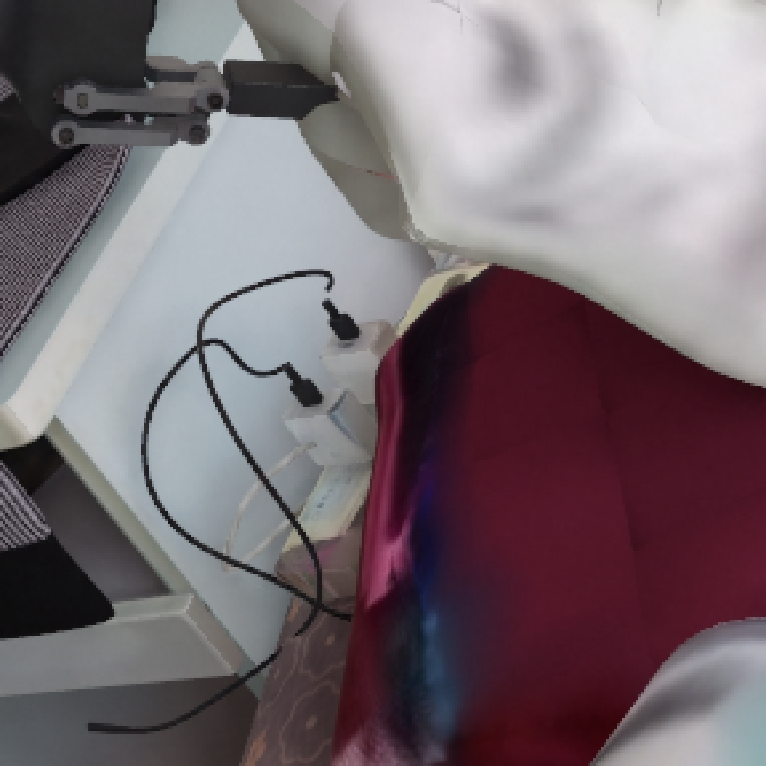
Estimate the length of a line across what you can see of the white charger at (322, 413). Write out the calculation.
Actual size ≈ 6.8 cm
Edge pixels: (286, 364), (359, 462)
Apparent size = √((359 − 286)² + (462 − 364)²) = 122 px
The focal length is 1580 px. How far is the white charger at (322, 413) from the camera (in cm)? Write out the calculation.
Depth = focal length × actual size ÷ apparent size = 1580 × 6.8 ÷ 122 = 88.1 cm
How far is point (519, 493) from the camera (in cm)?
63.7
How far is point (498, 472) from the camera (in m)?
0.653
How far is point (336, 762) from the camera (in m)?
0.604
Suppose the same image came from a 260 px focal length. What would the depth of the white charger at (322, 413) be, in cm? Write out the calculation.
Depth = focal length × actual size ÷ apparent size = 260 × 6.8 ÷ 122 = 14.5 cm
